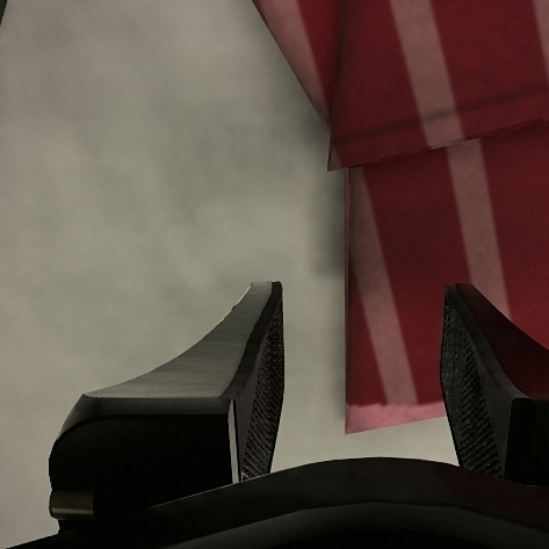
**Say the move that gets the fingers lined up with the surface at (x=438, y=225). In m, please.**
0.017 to the right, 0.017 up

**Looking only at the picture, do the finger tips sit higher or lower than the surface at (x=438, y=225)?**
lower

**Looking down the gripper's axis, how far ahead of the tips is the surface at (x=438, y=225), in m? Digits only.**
0.018

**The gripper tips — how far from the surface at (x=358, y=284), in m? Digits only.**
0.018

